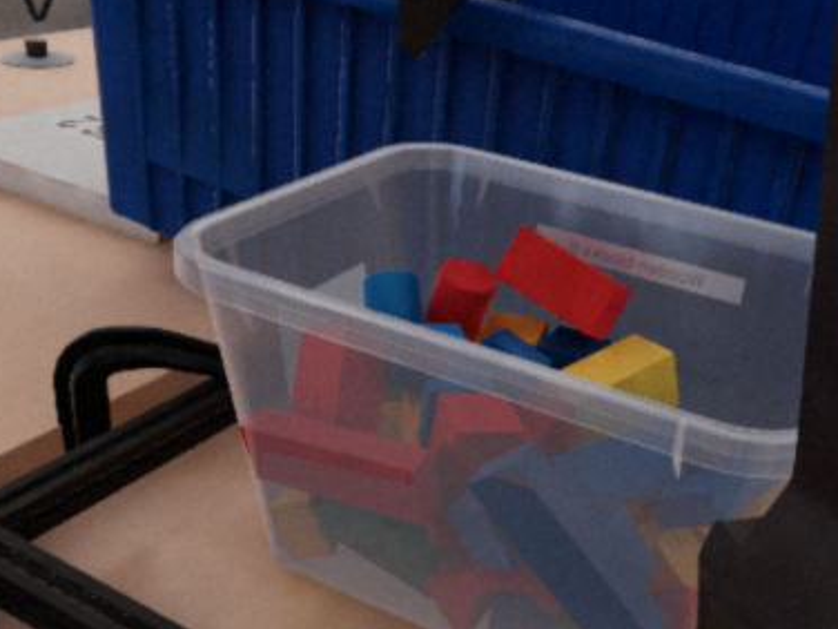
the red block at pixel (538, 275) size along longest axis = 5.9cm
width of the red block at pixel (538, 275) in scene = 2.7cm
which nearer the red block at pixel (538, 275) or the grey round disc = the red block
